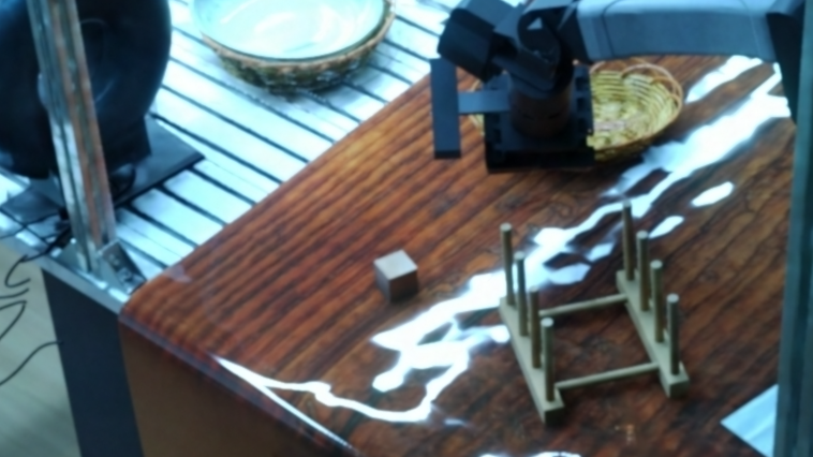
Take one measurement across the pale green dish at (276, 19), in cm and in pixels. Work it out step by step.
Real span: about 20.3 cm
Edge pixels: (188, 7), (382, 7)
Apparent span = 382 - 188 = 194 px
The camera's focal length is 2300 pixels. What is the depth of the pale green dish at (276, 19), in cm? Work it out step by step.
Distance = focal length * real span / apparent span = 2300 * 20.3 / 194 = 240.7 cm
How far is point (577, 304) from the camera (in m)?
2.08
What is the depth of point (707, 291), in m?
2.10
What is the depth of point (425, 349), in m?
2.08
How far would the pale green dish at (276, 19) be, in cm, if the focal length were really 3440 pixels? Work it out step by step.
Distance = focal length * real span / apparent span = 3440 * 20.3 / 194 = 360.0 cm
